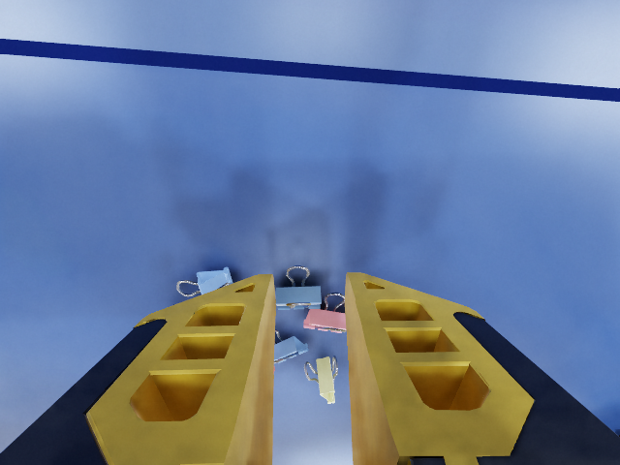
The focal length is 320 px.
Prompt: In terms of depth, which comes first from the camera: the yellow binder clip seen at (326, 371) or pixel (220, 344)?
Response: pixel (220, 344)

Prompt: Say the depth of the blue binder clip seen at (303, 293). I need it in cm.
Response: 10.3

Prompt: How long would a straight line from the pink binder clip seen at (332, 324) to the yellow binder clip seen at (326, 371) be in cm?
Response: 3.1

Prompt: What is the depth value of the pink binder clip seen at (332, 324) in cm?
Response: 10.9

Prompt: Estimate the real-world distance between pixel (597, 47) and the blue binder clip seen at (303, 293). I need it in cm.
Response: 9.3

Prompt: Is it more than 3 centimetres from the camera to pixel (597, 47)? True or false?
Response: true

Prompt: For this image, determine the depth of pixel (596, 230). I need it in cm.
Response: 9.8

